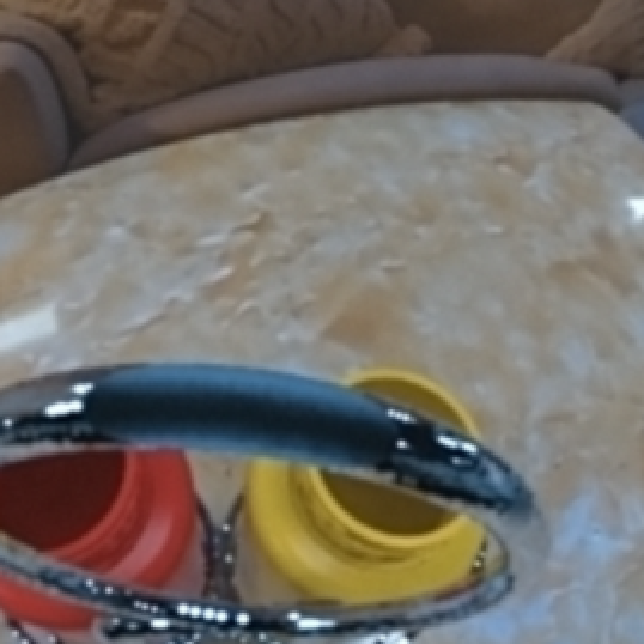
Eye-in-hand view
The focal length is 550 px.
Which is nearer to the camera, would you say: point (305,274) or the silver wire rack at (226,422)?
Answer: That's the silver wire rack at (226,422).
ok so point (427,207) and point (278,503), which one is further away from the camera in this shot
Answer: Point (427,207) is further.
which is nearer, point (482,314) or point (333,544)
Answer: Point (333,544) is closest.
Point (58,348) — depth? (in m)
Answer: 0.23 meters or so.
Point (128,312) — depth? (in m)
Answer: It's roughly 0.25 meters from the lens.
